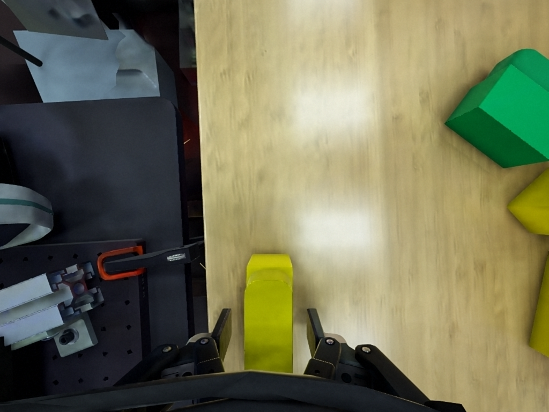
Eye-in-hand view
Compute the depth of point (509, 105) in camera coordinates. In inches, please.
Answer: 5.9 inches
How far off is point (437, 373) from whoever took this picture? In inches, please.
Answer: 7.2 inches
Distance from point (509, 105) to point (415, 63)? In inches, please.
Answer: 3.0 inches
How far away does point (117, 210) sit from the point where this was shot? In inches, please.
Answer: 9.4 inches
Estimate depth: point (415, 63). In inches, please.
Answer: 7.2 inches
